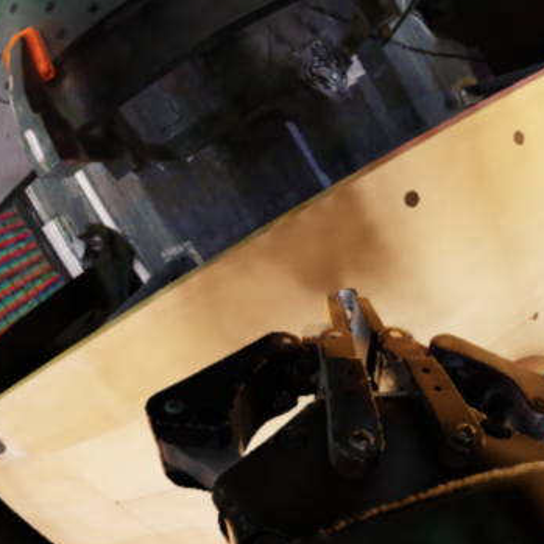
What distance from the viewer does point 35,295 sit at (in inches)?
32.89

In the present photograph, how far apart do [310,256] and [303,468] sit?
132mm

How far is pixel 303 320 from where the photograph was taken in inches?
8.01

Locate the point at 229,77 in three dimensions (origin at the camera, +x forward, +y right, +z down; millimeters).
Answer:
(887, -122, -537)

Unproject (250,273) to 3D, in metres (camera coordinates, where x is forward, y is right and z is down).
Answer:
(0.196, -0.012, 0.001)

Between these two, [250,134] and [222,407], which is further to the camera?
[250,134]

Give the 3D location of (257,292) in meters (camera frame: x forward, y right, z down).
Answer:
(0.199, -0.008, 0.011)

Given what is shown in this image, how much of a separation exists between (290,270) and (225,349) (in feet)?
0.209

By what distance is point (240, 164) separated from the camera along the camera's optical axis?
39.48 inches

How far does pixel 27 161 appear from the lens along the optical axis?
0.637 ft

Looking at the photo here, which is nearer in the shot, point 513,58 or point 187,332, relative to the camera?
point 187,332

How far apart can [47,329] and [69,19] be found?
797 mm

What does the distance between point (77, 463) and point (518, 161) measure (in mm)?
410

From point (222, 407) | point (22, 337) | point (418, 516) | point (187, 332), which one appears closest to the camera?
point (418, 516)

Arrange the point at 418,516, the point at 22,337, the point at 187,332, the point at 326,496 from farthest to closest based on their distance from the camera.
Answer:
1. the point at 22,337
2. the point at 187,332
3. the point at 326,496
4. the point at 418,516

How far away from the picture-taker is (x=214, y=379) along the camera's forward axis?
0.317ft

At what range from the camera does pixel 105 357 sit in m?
0.219

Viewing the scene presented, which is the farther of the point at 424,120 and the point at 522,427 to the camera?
the point at 424,120

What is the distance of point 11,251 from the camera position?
2.664 ft

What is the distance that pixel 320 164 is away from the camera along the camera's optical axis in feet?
3.260

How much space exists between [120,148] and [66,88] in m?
0.063

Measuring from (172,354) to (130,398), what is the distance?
0.179 feet

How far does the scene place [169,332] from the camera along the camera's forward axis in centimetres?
21.0
